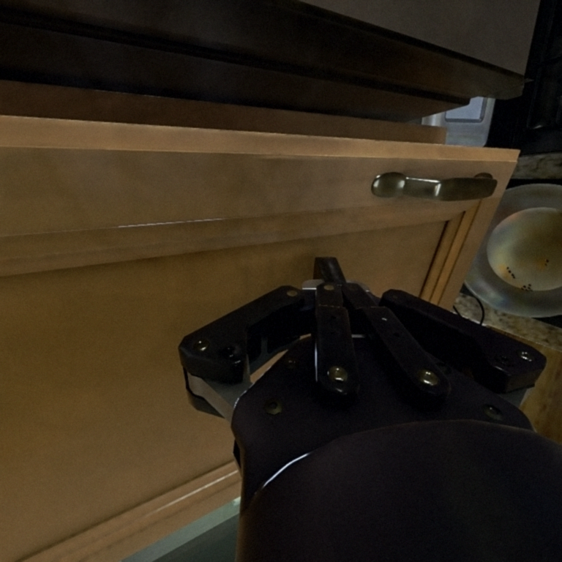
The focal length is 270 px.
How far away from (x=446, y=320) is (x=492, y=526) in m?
0.089

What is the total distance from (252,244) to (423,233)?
15.7cm

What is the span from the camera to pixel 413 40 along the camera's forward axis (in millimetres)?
137

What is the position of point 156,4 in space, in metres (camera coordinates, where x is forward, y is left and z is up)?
(0.104, 0.047, 0.106)

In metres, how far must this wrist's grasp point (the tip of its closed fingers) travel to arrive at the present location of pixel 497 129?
0.696

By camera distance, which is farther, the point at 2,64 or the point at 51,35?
the point at 2,64

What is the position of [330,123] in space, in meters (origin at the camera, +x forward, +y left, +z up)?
(0.239, -0.043, 0.138)

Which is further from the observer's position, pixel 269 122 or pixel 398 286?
pixel 398 286

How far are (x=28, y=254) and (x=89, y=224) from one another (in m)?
0.025

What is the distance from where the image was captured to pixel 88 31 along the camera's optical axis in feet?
0.383

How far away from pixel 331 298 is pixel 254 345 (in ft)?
0.128

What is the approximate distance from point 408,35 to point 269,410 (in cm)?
18.0

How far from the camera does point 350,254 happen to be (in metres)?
0.201

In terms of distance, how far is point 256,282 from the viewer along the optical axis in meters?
0.173

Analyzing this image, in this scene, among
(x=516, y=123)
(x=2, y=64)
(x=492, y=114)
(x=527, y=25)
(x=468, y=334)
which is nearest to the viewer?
(x=468, y=334)

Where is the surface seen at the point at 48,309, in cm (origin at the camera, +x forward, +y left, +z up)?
(12.5, 10.7, -1.3)

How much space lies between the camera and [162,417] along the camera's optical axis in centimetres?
18.9

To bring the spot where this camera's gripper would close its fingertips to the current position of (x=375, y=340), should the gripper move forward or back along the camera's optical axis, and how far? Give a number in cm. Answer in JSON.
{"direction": "back", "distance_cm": 8.0}

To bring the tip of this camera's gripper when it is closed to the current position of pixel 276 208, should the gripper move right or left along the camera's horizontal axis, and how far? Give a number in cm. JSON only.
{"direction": "left", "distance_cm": 3.0}

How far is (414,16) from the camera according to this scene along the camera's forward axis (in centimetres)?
13.3

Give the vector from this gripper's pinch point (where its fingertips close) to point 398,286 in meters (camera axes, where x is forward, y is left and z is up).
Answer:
(0.075, -0.080, -0.011)

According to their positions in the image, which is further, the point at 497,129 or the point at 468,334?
the point at 497,129

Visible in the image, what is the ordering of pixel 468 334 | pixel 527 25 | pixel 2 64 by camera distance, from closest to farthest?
pixel 468 334 → pixel 2 64 → pixel 527 25

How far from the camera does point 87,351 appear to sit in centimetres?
14.3

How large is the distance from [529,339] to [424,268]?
25.51 inches

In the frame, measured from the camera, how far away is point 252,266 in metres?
0.166

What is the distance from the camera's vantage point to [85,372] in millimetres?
147
